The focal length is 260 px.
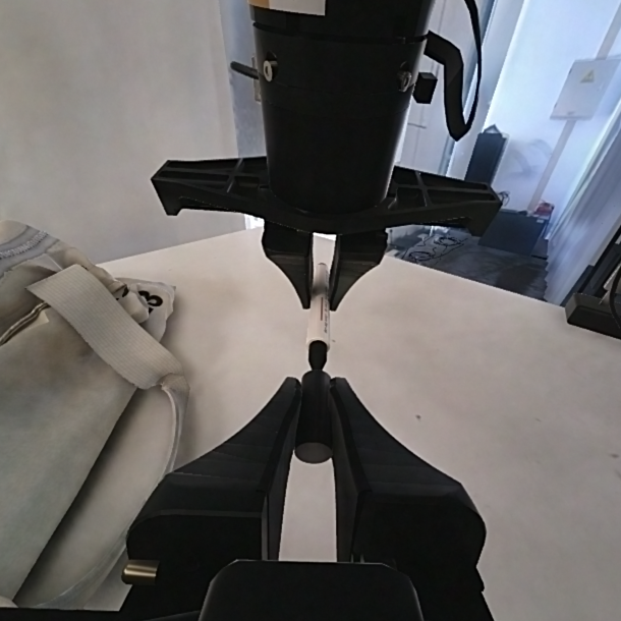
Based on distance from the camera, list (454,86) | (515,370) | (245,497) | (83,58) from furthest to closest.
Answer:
(83,58), (515,370), (454,86), (245,497)

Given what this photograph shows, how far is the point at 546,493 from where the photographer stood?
18.1 centimetres

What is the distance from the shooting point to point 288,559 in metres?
0.152

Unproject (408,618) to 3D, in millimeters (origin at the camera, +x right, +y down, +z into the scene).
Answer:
(9, 28, 24)

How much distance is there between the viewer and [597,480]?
188mm

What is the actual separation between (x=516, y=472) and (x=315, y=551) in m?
0.158

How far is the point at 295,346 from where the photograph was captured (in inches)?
12.05

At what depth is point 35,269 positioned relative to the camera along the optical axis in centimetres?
22.2

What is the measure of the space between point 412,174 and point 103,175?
552 mm

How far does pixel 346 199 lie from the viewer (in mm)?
103

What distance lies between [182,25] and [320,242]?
450mm

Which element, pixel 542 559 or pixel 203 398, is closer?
pixel 542 559

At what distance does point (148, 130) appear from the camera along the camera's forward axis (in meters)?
0.485

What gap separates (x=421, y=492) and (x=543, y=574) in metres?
0.190

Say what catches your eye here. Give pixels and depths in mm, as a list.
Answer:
- white marker (319,335): 143 mm

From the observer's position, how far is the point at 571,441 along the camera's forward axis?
213mm

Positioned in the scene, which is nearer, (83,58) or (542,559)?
(542,559)

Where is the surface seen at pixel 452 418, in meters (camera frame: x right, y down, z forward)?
(0.128, 0.097, 0.230)
